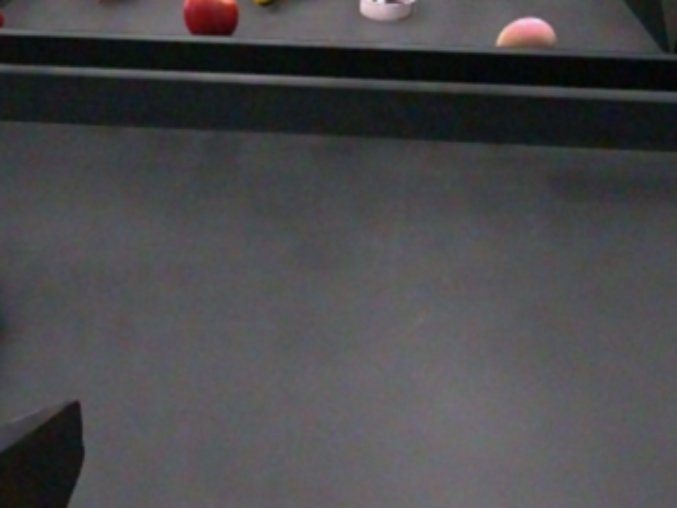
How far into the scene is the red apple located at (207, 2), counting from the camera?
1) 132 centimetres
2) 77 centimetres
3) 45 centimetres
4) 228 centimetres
2
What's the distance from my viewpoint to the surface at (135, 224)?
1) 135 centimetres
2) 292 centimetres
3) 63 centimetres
3
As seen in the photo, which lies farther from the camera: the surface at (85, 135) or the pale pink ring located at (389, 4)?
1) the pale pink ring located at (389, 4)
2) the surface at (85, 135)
1
